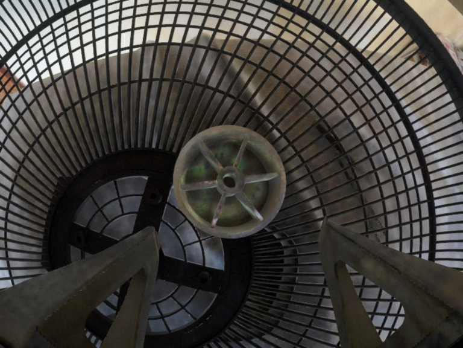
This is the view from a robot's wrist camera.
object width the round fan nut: 5.3 cm.
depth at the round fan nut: 11.3 cm.
